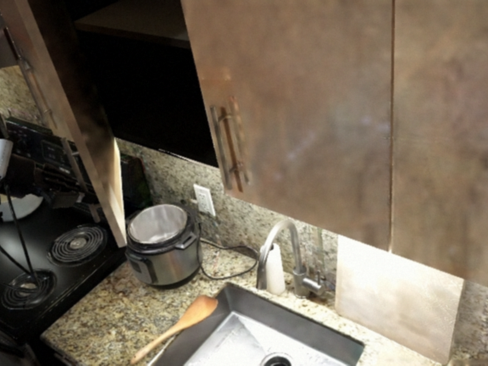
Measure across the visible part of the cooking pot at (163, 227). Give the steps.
Physical size ≈ 19.8 cm
Opposite edges: (131, 237), (185, 210)
Apparent size = √((185 - 131)² + (237 - 210)²) = 60 px
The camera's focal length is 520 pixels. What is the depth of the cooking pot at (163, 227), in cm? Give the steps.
Distance = focal length × physical size / apparent size = 520 × 19.8 / 60 = 171.6 cm
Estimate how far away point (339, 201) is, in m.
0.974
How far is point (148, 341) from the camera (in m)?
1.604
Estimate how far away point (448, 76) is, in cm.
70.7
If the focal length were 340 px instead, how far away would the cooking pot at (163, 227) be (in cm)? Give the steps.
Distance = focal length × physical size / apparent size = 340 × 19.8 / 60 = 112.2 cm
